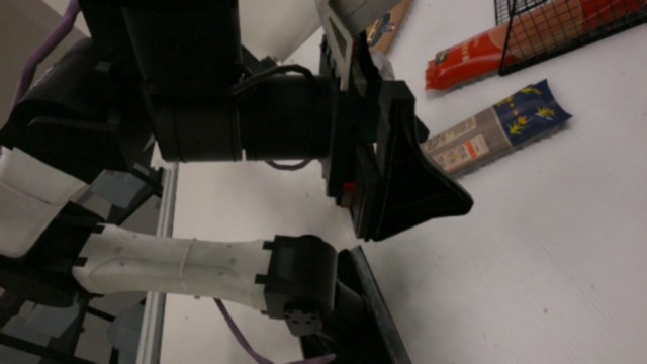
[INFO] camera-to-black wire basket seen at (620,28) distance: 49.2 cm
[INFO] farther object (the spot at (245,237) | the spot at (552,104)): The spot at (245,237)
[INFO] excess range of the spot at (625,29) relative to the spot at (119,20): 29.0 cm
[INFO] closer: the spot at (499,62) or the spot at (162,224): The spot at (499,62)
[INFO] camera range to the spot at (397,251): 51.8 cm
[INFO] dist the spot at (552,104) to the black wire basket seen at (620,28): 13.3 cm
